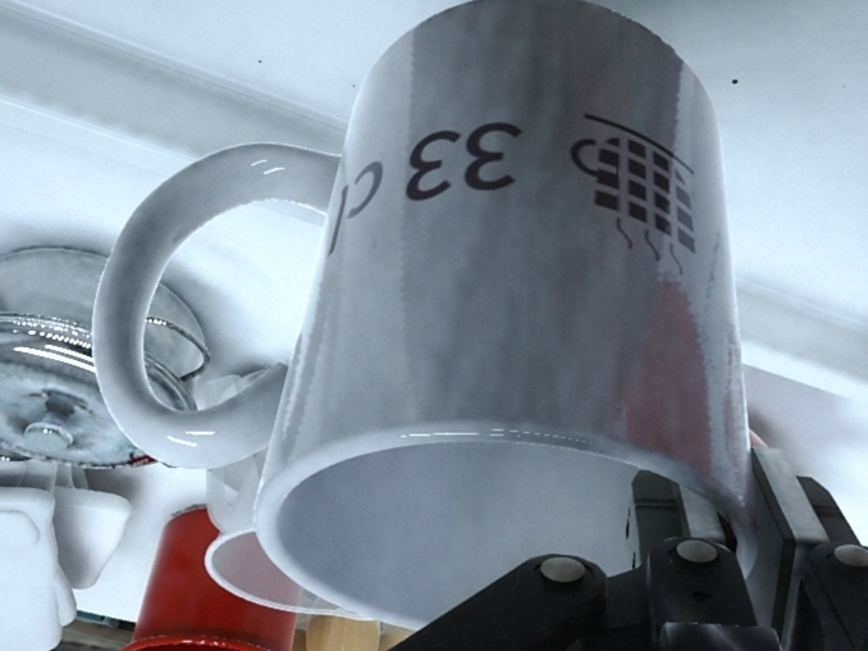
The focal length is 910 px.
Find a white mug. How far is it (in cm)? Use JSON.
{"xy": [567, 178], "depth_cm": 14.3}
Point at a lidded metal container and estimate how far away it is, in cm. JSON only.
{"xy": [59, 271], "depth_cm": 33.2}
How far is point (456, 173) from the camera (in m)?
0.144
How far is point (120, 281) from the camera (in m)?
0.165
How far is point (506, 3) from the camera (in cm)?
16.7
